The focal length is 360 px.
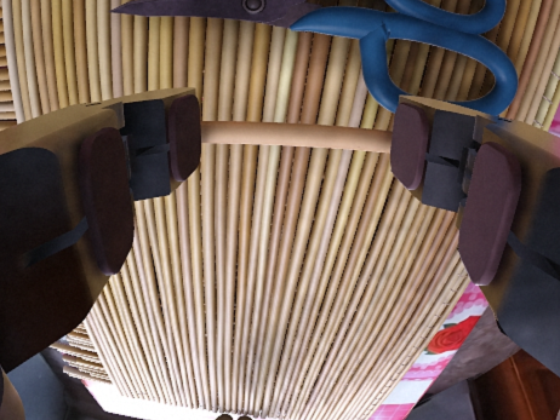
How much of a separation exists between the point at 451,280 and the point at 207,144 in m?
0.193

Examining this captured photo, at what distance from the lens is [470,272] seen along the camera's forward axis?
7.2 cm

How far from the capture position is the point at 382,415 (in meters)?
0.414

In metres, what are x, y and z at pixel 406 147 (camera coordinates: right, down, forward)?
(0.046, -0.023, 0.125)

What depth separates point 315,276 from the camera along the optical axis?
243 mm

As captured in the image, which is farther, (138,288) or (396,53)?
(138,288)

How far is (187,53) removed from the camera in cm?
16.3

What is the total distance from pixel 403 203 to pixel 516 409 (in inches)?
38.46

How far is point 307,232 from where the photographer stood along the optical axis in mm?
220

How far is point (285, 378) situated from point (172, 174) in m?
0.277

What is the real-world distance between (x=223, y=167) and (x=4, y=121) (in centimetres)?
15.9

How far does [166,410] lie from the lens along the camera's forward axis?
433 millimetres

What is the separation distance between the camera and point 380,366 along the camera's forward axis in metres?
0.310

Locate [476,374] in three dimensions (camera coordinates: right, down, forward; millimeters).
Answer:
(615, 499, 923)

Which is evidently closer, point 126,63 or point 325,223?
point 126,63

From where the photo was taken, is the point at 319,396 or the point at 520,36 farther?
the point at 319,396

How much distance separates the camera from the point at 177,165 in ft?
0.387
